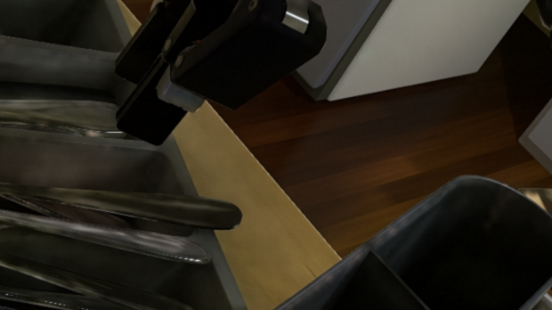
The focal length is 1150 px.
camera depth of the knife at column 53, row 114 (m): 0.562
camera-to-spot at column 374, row 256 distance (m): 0.392
dist the knife at column 53, row 114 to the spot at column 357, row 265 (m): 0.227
sensor-to-spot at column 357, row 265 distance (m): 0.391
